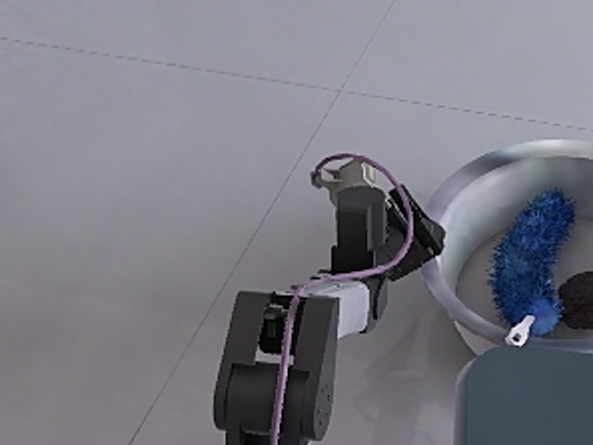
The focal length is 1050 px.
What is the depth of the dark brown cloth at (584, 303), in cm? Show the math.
True size ~ 7.6 cm
Opposite edges: (584, 271), (584, 329)
Size in pixels = 329 - 271 = 58 px
Distance = focal length * true size / size in pixels = 1050 * 7.6 / 58 = 137.6 cm
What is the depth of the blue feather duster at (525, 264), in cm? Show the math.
True size ~ 9.4 cm
Opposite edges: (487, 259), (556, 269)
Size in pixels = sqrt((556 - 487)**2 + (269 - 259)**2) = 70 px
Distance = focal length * true size / size in pixels = 1050 * 9.4 / 70 = 141.0 cm
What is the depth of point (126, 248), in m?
1.55
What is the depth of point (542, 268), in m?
1.37
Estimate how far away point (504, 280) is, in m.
1.36
